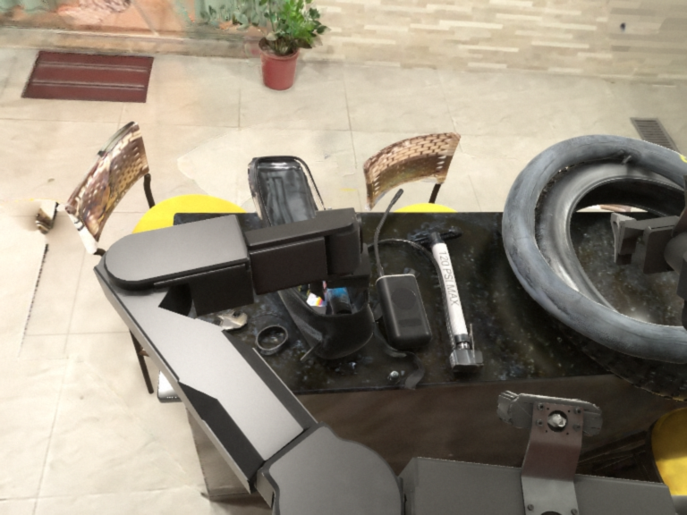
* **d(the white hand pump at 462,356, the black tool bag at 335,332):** 236 millimetres.
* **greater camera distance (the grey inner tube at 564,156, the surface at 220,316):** The grey inner tube at 564,156.
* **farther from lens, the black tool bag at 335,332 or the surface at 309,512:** The black tool bag at 335,332.
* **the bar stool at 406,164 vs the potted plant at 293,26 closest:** The bar stool.
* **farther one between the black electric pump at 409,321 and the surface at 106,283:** The black electric pump at 409,321.
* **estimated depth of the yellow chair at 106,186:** 1383 millimetres.
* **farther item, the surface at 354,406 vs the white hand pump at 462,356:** The surface at 354,406.
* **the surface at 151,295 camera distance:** 641 millimetres.
